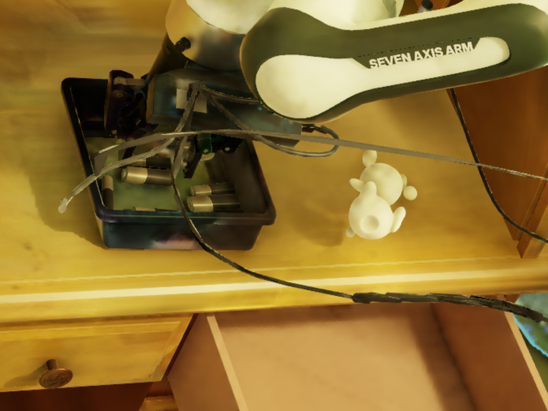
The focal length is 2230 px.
**Question:** The large battery @ x=143, y=179 — depth? Give it in m. Round it.
**Answer:** Around 2.1 m

**Question:** does the camera sit more than 3.7 m from the toy @ x=370, y=214
**Answer:** No

**Question:** What's the camera depth reading for the spot at pixel x=122, y=128? Give it in m. Round it.
**Answer:** Around 2.0 m

**Question:** Check which of the spot at pixel x=167, y=133 and the spot at pixel x=436, y=374 is farther from the camera.
**Answer:** The spot at pixel x=436, y=374

**Question:** Say how far the spot at pixel x=436, y=374 is from the spot at pixel x=183, y=356. Give it in m. Round it.
**Answer:** Around 0.3 m

